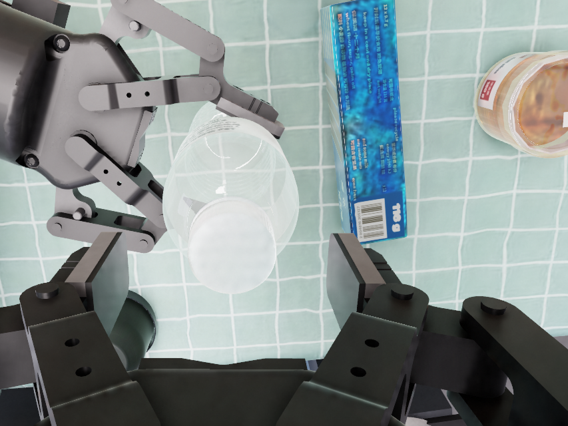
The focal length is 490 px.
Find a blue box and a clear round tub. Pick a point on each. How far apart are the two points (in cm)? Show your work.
Blue box: pixel (351, 68), depth ~ 39.1 cm
Clear round tub: pixel (488, 117), depth ~ 42.8 cm
Gap in the image plane ~ 13.2 cm
Depth gap = 42.8 - 39.1 = 3.7 cm
Total distance = sqrt(gap in the image plane**2 + depth gap**2) = sqrt(13.2**2 + 3.7**2) = 13.7 cm
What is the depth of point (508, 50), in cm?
43.8
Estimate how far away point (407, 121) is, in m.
0.46
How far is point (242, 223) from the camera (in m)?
0.16
